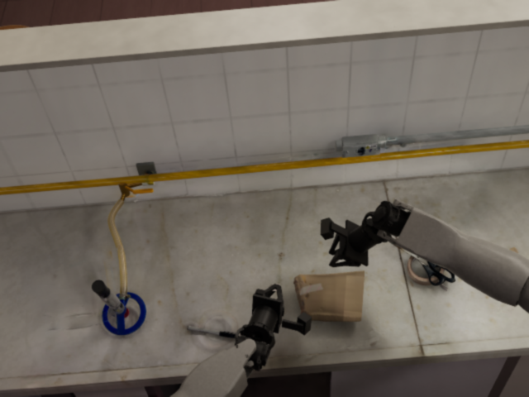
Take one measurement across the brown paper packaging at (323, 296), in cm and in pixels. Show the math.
Actual span ≈ 16.6 cm
Endpoints: (296, 296), (362, 296)
Apparent span = 362 - 296 = 66 px
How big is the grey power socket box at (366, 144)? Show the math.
Actual span ≈ 13.9 cm
Endpoints: (334, 148), (385, 143)
Apparent span = √((385 - 334)² + (148 - 143)²) = 51 px
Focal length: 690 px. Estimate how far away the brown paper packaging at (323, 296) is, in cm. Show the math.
Depth = focal length · actual span / apparent span = 690 · 16.6 / 66 = 173.5 cm
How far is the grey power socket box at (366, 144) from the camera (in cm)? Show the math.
Depth = focal length · actual span / apparent span = 690 · 13.9 / 51 = 188.1 cm
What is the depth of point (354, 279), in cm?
174.8
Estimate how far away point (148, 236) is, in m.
1.974
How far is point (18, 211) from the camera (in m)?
2.058
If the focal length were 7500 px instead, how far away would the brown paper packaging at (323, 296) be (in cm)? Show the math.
Depth = focal length · actual span / apparent span = 7500 · 16.6 / 66 = 1886.4 cm
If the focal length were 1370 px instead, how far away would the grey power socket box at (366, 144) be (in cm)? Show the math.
Depth = focal length · actual span / apparent span = 1370 · 13.9 / 51 = 373.4 cm
